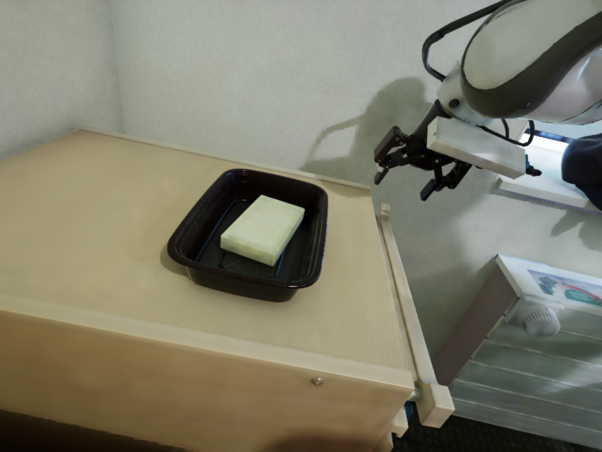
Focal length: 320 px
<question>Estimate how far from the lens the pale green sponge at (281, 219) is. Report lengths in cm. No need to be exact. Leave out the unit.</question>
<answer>41</answer>
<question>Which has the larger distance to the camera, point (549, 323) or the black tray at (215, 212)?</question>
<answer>point (549, 323)</answer>
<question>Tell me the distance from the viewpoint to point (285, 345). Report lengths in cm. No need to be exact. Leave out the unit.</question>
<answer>29</answer>
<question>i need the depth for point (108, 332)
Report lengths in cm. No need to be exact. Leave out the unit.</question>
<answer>26</answer>
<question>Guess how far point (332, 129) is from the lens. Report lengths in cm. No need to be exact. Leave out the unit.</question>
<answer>64</answer>
